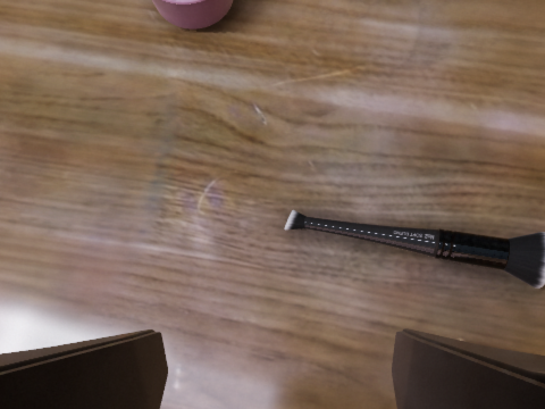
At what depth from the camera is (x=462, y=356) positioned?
0.071m

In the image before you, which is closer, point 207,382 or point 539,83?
point 207,382

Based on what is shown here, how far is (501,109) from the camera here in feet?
1.187

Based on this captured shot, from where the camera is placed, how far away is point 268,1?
38.2 cm

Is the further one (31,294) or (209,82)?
(209,82)

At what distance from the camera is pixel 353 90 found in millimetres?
367

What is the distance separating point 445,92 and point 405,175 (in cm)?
6.0

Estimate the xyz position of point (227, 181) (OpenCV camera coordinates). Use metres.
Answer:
(-0.026, -0.014, 0.354)

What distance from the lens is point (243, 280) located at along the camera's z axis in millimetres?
341

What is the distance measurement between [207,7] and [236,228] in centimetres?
13.0

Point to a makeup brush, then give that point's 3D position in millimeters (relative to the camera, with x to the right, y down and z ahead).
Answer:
[492,250], at (119, 25, 320)

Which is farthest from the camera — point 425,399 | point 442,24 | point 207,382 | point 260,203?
point 442,24

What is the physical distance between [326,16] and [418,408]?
324mm

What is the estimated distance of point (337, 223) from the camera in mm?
338

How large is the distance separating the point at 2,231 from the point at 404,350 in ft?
0.997

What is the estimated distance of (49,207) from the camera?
0.353 meters

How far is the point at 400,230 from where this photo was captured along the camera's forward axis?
332mm

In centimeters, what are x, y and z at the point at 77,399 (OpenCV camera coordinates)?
(-2.4, 2.4, 7.6)
